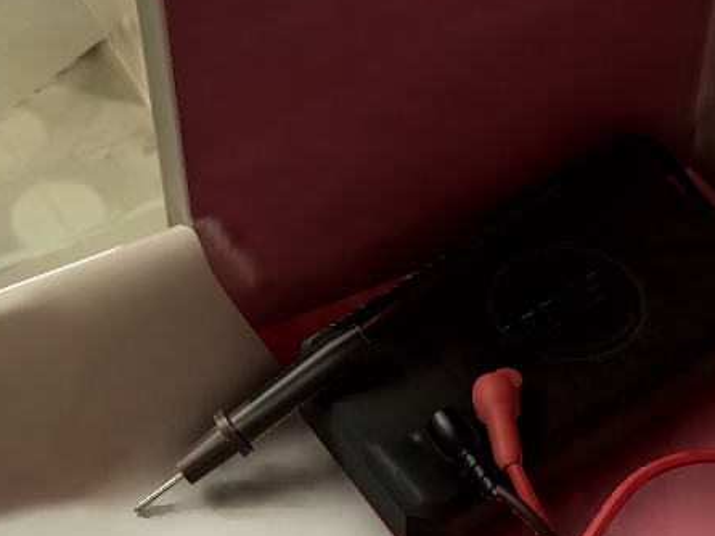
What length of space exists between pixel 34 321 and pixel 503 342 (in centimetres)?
11.3

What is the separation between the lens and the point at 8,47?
1.46 m

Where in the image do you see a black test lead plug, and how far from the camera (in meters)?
[457,448], 0.364 meters

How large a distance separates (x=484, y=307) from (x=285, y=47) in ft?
0.28

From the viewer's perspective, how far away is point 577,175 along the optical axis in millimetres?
424

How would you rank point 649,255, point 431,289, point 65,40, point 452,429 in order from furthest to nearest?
point 65,40, point 649,255, point 431,289, point 452,429

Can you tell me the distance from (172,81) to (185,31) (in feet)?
0.05

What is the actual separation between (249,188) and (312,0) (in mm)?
52

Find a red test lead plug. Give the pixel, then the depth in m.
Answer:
[487, 397], 0.373 m

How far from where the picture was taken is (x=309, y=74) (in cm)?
38.1

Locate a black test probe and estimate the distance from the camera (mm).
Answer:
[288,387], 383 mm

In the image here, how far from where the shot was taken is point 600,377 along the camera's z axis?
0.39m

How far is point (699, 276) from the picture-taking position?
41.2 centimetres

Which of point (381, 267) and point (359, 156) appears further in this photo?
point (381, 267)

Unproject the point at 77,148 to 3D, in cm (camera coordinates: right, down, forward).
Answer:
(-23.4, -10.0, 135.3)

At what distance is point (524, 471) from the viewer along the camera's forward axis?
37.2cm

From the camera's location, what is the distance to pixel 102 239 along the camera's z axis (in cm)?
127.2

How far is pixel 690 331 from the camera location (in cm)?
39.8

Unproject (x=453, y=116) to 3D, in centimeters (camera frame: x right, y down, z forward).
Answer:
(2.4, -3.9, 41.3)
